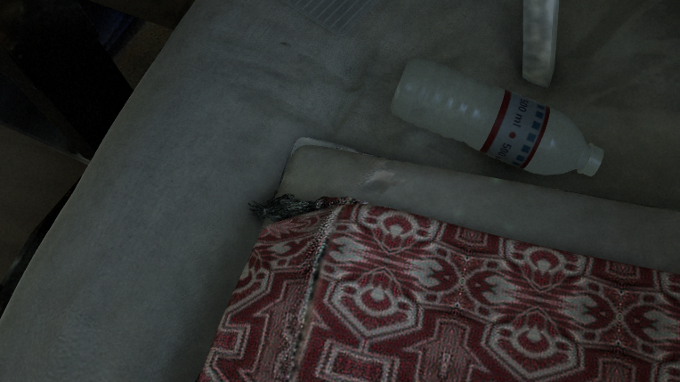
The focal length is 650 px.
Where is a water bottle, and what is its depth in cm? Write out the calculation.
Pixel: (544, 141)
Endpoints: (398, 83), (588, 158)
Size in the image = sqrt((588 - 398)^2 + (158 - 83)^2) = 204 px
Actual size: about 19.0 cm
Distance = focal length * actual size / size in the image = 650 * 19.0 / 204 = 60.5 cm
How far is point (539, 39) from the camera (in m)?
0.648
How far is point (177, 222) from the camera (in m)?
0.570
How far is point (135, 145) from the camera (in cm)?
62.3
